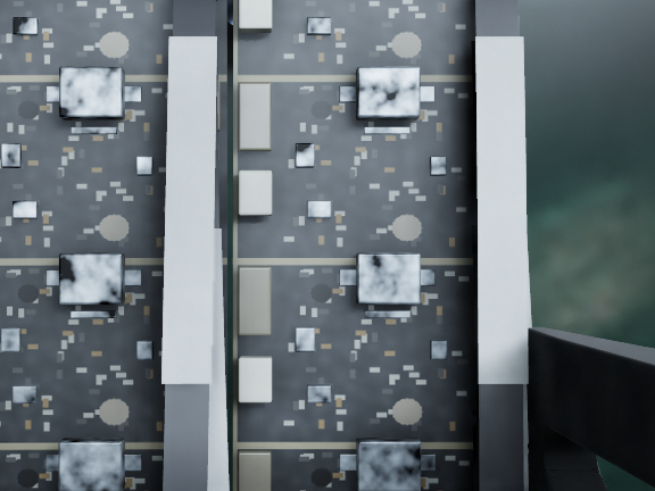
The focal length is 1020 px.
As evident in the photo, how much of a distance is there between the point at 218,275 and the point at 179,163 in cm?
1.4

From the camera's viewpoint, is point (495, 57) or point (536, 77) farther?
point (536, 77)

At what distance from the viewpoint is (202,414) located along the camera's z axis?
115 millimetres

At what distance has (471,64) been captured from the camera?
12.6 cm

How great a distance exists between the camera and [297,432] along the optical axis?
0.407 feet

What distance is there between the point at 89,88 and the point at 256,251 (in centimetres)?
2.8

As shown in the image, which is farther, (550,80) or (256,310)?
(550,80)

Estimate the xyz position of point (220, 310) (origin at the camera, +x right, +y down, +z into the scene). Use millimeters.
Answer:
(-12, 8, 118)

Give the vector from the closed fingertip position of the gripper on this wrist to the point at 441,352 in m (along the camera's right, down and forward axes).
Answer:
(0.028, -0.004, 0.000)

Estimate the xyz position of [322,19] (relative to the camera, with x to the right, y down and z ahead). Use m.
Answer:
(-0.001, -0.027, 0.124)

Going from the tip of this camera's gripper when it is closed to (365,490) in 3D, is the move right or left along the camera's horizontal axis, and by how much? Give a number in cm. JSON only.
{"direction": "right", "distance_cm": 1.9}

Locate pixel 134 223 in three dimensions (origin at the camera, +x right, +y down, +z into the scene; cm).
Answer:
(-2.3, -0.3, 12.4)

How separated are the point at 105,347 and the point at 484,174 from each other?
5.0 centimetres

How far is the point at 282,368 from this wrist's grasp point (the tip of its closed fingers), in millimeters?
9

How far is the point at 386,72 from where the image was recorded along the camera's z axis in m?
0.123

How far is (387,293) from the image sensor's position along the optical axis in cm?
12.2

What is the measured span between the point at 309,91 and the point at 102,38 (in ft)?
0.086

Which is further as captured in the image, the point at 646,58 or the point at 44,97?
the point at 646,58

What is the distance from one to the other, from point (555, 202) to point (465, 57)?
9.5 centimetres

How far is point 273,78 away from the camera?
0.409 feet

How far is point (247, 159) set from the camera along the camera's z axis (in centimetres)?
12.4

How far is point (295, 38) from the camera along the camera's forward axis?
12.5cm

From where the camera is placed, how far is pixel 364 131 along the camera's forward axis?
0.409 ft
